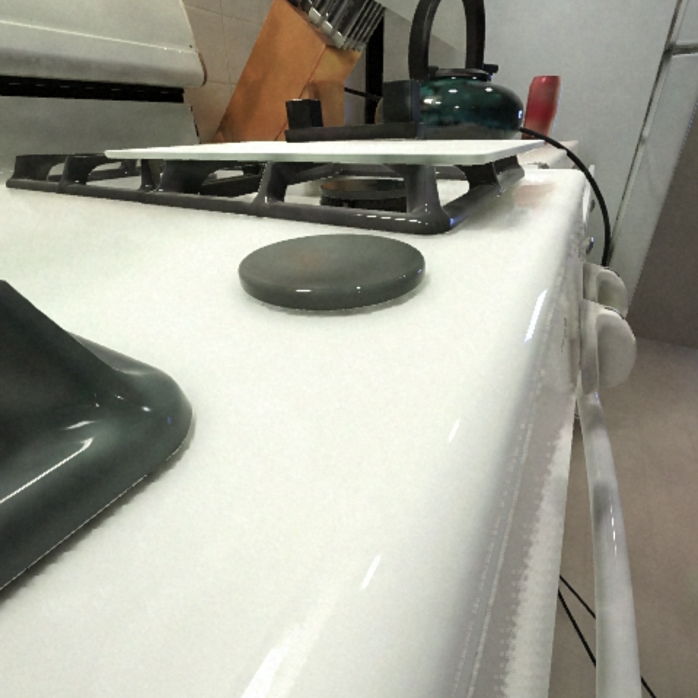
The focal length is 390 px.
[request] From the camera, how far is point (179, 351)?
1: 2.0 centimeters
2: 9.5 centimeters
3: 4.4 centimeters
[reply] 2: 9.5 centimeters
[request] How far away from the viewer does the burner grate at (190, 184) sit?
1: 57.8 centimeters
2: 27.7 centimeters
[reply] 2: 27.7 centimeters
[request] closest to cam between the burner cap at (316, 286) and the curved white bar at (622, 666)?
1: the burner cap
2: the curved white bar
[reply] 1: the burner cap
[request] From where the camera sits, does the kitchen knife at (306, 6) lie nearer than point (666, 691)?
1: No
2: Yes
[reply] 2: Yes
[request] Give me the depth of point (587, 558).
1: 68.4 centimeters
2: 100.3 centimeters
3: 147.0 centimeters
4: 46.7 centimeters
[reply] 2: 100.3 centimeters
